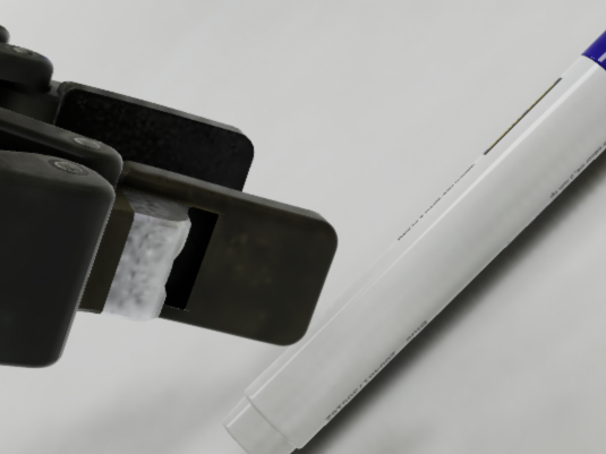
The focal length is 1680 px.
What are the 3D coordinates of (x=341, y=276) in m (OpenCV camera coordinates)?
(0.008, 0.010, 0.341)

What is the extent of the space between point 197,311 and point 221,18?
0.810 feet

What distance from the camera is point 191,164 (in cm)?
31.5

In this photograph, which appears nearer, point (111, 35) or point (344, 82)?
point (344, 82)

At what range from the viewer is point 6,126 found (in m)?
0.245

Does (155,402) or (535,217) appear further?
(155,402)

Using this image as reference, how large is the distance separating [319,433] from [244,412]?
0.052 ft

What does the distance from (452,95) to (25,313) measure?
0.158 metres

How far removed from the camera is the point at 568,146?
11.67 inches

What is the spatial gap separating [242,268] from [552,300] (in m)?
0.056

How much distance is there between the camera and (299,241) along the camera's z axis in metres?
0.267

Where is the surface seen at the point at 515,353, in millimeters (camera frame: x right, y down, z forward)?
(36, 21, 282)

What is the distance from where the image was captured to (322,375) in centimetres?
29.6

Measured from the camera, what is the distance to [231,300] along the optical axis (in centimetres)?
26.7

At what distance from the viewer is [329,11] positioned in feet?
1.467

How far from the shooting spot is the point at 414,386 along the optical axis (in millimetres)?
296

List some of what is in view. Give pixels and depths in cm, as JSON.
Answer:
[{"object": "white marker", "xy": [408, 275], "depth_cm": 29.7}]
